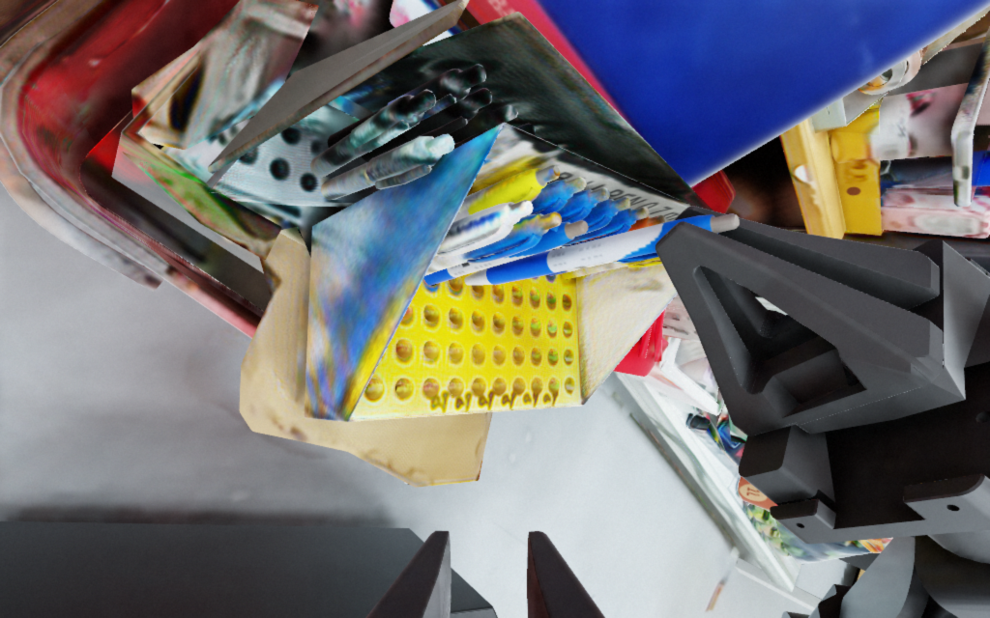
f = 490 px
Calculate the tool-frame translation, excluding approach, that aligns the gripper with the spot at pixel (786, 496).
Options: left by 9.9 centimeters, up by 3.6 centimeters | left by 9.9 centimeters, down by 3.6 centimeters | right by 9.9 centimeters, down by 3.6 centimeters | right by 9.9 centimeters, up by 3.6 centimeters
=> right by 9.9 centimeters, down by 3.6 centimeters
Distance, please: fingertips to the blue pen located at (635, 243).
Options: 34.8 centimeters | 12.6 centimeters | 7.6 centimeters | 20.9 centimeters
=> 12.6 centimeters
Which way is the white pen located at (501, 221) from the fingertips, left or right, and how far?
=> Right by 0.3 centimeters
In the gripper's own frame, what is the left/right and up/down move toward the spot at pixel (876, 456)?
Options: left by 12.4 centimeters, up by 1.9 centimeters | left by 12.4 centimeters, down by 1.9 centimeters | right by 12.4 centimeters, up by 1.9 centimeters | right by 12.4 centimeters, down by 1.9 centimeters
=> right by 12.4 centimeters, down by 1.9 centimeters
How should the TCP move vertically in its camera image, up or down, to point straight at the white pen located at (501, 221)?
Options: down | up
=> up
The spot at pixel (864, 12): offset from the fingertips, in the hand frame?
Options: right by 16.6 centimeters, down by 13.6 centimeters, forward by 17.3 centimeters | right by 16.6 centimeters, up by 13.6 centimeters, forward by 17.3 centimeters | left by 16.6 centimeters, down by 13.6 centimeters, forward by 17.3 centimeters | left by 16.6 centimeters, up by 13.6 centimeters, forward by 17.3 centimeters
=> right by 16.6 centimeters, up by 13.6 centimeters, forward by 17.3 centimeters
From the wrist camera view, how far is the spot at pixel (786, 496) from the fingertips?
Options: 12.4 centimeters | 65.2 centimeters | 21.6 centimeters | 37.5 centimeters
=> 12.4 centimeters
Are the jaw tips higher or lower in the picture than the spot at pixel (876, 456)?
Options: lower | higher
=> lower
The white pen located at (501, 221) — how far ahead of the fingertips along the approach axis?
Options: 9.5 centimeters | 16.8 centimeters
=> 9.5 centimeters
